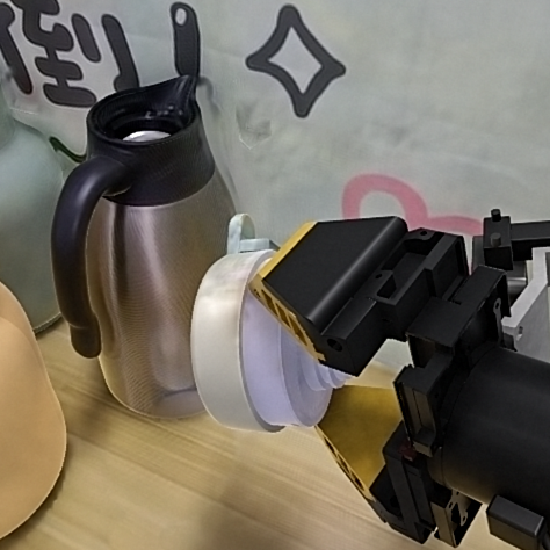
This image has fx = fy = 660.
From the camera's viewpoint, is the spot at [391, 310] closer in than the spot at [172, 245]? Format: JSON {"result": true}
camera to the spot at [543, 248] distance pls
(in cm) Roughly is fine. Format: JSON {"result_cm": 29}
Which has more distance from the camera: the spot at [491, 101] or the spot at [526, 308]? Format: JSON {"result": "spot at [491, 101]"}
What's the depth to the spot at [37, 121] in cm? Roughly is fine. Format: JSON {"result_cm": 56}
what is distance of the spot at [216, 353] to the camera
(in cm) Roughly is fine. Format: JSON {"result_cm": 28}
